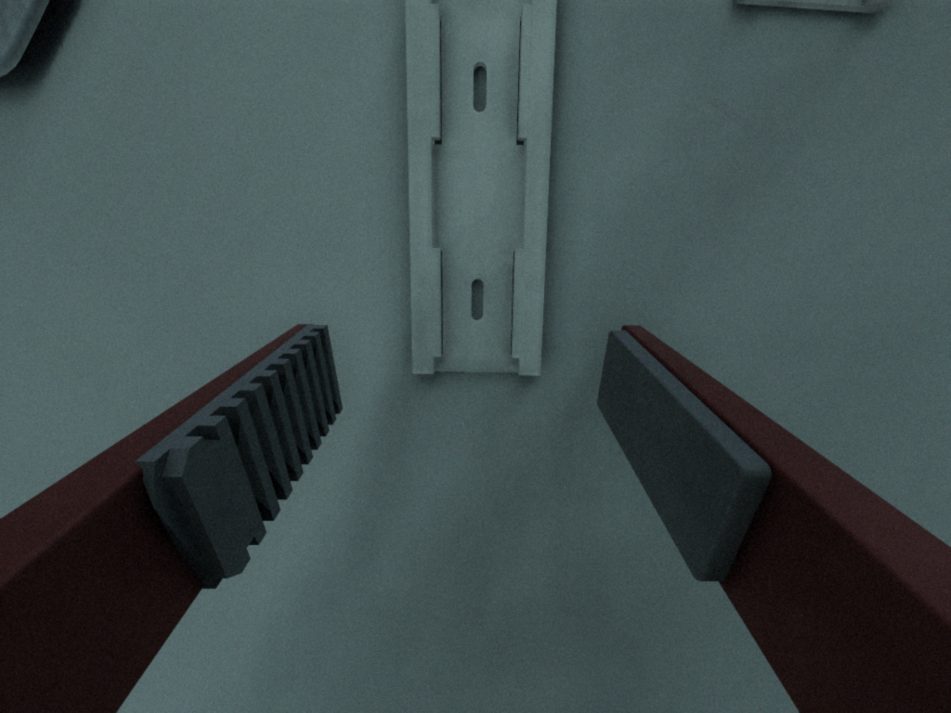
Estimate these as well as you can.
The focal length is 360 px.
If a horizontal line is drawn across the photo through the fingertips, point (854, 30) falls above it.
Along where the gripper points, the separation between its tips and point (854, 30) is 6 cm.
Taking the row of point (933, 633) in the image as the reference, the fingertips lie above it.
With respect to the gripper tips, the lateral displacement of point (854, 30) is 11 cm to the right.
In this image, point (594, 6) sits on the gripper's right.
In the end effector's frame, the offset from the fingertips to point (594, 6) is 3 cm to the right, 8 cm up and 7 cm forward.
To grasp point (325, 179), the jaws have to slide left.
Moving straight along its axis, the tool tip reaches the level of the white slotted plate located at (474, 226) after 5 cm.
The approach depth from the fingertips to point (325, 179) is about 5 cm.
